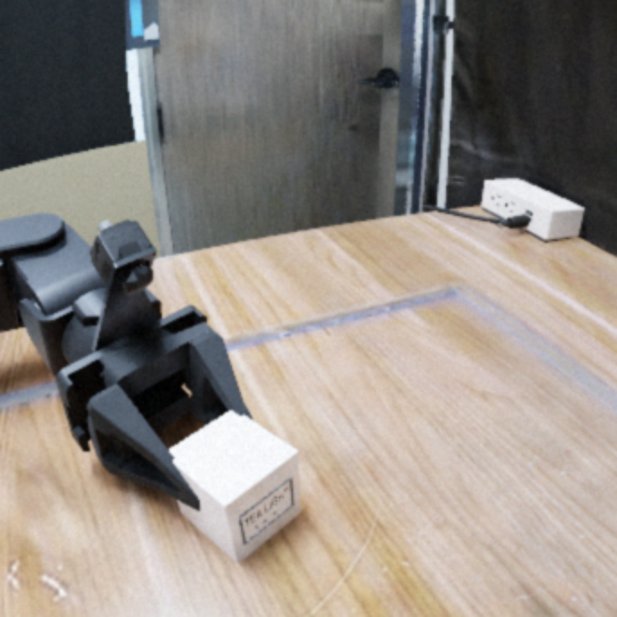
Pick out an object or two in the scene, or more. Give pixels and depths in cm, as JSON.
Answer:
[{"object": "small white box", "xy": [249, 488], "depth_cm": 24.3}, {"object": "white power outlet box", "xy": [560, 222], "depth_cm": 63.7}]

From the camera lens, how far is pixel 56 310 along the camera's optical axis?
32.1cm

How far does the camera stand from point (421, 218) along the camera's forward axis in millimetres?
714

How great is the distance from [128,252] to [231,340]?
20.8 centimetres

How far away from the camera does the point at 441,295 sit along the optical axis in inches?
20.32

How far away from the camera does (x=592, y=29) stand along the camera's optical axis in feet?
1.768

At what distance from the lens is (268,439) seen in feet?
0.891

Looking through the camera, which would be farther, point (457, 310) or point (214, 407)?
point (457, 310)

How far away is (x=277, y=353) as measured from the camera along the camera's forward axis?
0.433 metres

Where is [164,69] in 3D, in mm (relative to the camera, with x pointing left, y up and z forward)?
(473, 788, 1565)

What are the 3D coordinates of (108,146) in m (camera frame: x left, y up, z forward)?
(0.631, 0.519, 1.535)

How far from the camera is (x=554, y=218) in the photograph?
2.065 ft

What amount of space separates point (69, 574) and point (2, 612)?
0.047 metres

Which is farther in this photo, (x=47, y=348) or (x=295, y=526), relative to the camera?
(x=47, y=348)

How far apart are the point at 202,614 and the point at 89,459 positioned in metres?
0.145

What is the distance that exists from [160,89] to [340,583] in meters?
1.679

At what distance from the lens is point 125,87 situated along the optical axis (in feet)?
4.899
